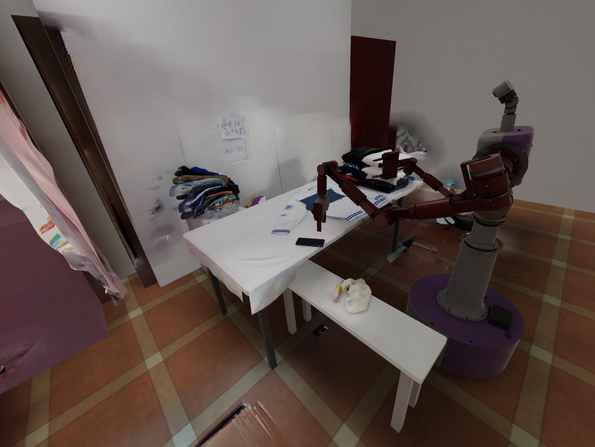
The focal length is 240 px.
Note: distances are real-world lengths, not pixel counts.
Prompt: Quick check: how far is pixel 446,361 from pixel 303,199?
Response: 1.36 m

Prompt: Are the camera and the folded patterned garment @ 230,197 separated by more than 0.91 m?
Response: yes

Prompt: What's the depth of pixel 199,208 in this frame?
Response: 1.90 m

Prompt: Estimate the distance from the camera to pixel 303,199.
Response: 1.93 m

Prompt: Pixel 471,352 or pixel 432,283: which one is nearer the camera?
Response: pixel 471,352

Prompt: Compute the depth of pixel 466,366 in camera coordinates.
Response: 1.27 m

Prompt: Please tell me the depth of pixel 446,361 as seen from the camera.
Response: 1.31 m

